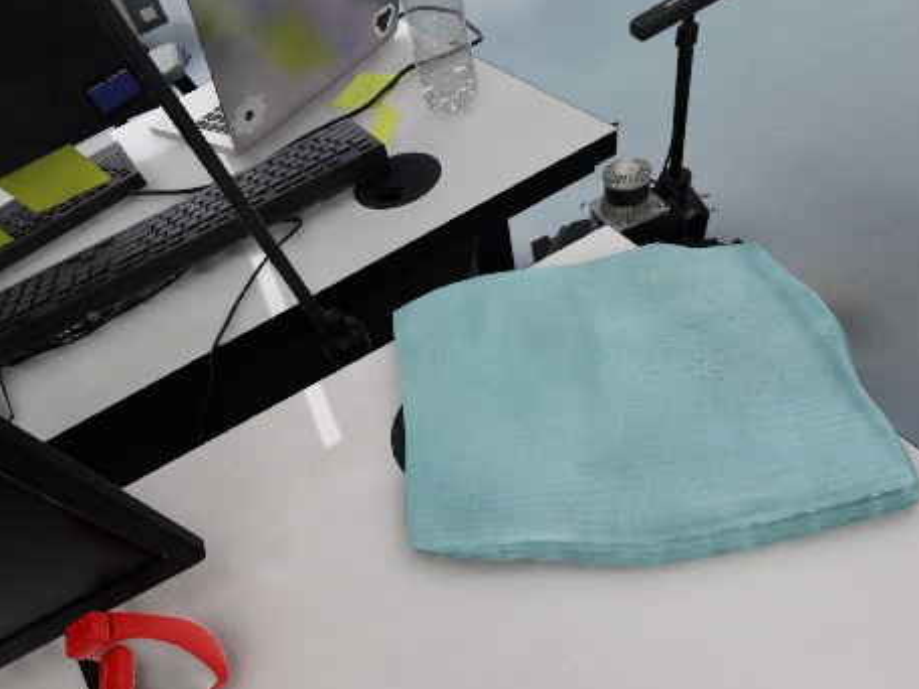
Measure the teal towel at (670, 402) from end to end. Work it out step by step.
Real size ≈ 24.4 cm
Endpoints: (405, 452), (854, 368)
Size in pixels = √((854 − 405)² + (452 − 368)²) = 457 px
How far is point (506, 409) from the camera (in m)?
0.314
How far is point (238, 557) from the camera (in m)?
0.320
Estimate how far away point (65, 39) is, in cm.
38.8
